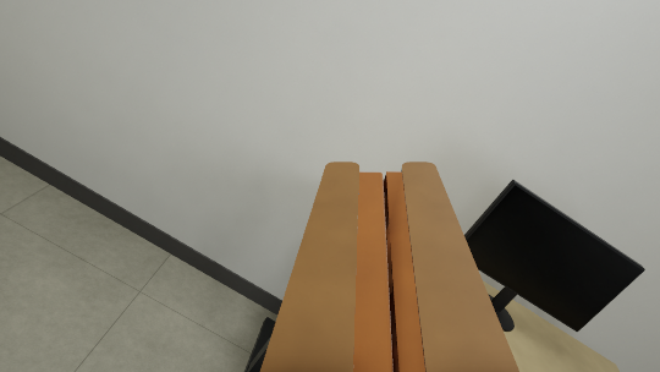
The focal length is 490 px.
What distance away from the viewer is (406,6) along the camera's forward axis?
1748 mm

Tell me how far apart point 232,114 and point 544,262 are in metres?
1.32

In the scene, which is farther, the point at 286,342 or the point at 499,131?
the point at 499,131

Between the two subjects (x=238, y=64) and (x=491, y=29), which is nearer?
(x=491, y=29)

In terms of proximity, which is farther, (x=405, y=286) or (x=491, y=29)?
(x=491, y=29)

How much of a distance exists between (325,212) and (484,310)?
0.066ft

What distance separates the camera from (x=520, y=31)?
172.9cm

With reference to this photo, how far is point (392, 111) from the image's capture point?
190.7cm

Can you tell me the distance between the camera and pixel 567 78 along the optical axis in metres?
1.77

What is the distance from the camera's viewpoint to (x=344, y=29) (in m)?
1.81

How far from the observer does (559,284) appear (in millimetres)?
1788

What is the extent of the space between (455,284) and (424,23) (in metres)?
1.85

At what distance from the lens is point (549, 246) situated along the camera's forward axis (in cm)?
173.3

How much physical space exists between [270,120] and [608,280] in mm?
1413

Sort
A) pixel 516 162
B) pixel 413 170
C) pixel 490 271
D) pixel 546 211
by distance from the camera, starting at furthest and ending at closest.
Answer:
1. pixel 516 162
2. pixel 490 271
3. pixel 546 211
4. pixel 413 170

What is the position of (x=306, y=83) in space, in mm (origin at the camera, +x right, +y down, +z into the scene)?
(-91, -397, 1908)

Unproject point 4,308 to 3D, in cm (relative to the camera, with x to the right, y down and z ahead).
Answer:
(-106.4, 40.1, 167.2)

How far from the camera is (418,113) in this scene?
1895 mm

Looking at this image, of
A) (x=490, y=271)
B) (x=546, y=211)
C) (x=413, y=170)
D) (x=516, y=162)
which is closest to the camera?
(x=413, y=170)

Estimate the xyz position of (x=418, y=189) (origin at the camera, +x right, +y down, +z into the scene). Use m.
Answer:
(0.010, 0.000, 0.057)

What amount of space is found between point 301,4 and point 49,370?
4.835ft

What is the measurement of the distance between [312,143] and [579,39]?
42.17 inches

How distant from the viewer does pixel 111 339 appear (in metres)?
1.79
